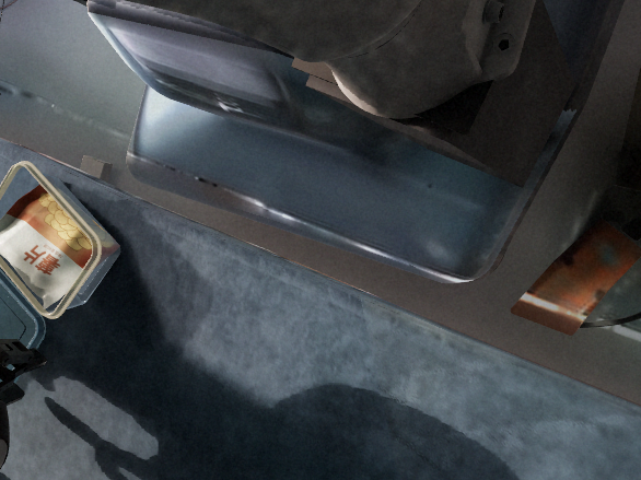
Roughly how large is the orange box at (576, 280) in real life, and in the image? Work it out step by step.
True span ≈ 18.4 cm
Edges: (540, 323), (619, 231)
Span in the image = √((619 - 540)² + (323 - 231)²) = 121 px
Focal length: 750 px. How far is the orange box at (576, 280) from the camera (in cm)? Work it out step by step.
Depth = focal length · true span / span in the image = 750 · 18.4 / 121 = 114.0 cm
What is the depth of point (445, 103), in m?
0.602
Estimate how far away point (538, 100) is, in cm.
82.0
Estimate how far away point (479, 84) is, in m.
0.589
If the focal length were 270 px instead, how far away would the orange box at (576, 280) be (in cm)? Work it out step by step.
Depth = focal length · true span / span in the image = 270 · 18.4 / 121 = 41.1 cm
